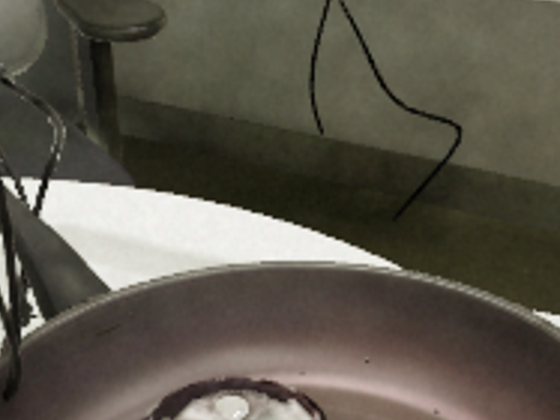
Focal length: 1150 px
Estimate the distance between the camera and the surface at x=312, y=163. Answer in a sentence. It's about 253 centimeters away.
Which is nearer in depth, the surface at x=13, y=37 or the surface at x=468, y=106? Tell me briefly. Should be the surface at x=13, y=37.
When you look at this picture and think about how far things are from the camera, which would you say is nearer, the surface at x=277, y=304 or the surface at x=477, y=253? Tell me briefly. Closer: the surface at x=277, y=304
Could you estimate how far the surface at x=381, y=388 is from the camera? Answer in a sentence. The surface at x=381, y=388 sits about 61 centimeters away.
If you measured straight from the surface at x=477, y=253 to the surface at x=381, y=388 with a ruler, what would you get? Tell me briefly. Approximately 164 centimeters.
